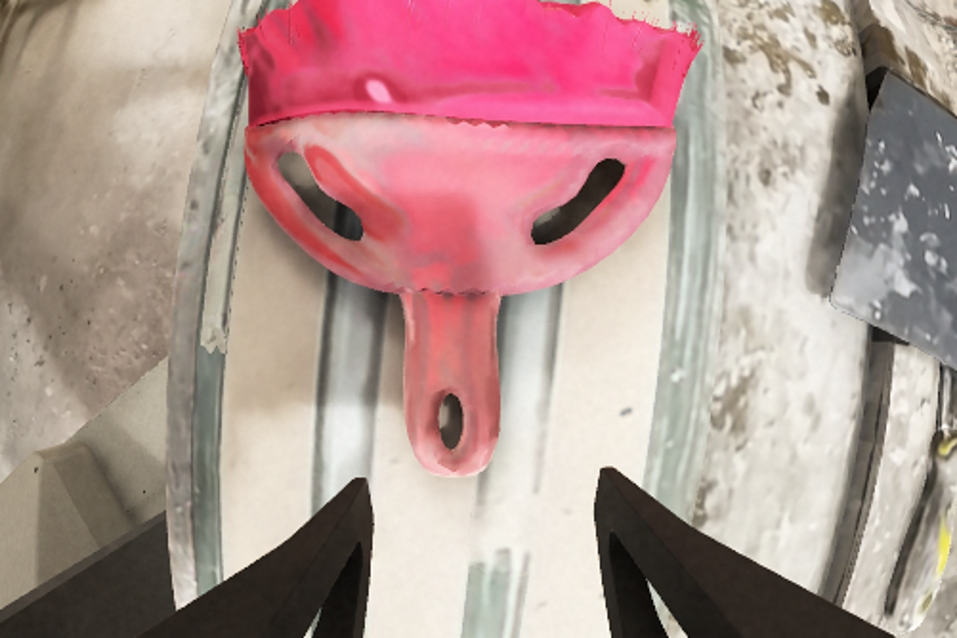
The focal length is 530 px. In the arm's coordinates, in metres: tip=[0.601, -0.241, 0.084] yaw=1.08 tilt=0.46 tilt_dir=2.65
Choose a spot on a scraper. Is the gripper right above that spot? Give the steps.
Scraper: pixel (923, 560)
Where the gripper would land: (479, 442)
Offset right in the picture ≈ 0.229 m
Offset up in the picture ≈ -0.078 m
Picture right, in the arm's axes = (cos(yaw), sin(yaw)) = (cos(1.08), sin(1.08)) = (0.471, 0.882)
Picture up, in the arm's axes = (-sin(yaw), cos(yaw)) = (-0.882, 0.471)
Move = offset right × picture right + offset up × picture up = 0.229 × (0.471, 0.882) + (-0.078) × (-0.882, 0.471) = (0.177, 0.165) m
New position = tip + move = (0.601, -0.241) + (0.177, 0.165) = (0.778, -0.076) m
Distance to move = √(0.177² + 0.165²) = 0.242 m
Lined up (within 0.02 m)? 0.242 ≥ 0.02, so no
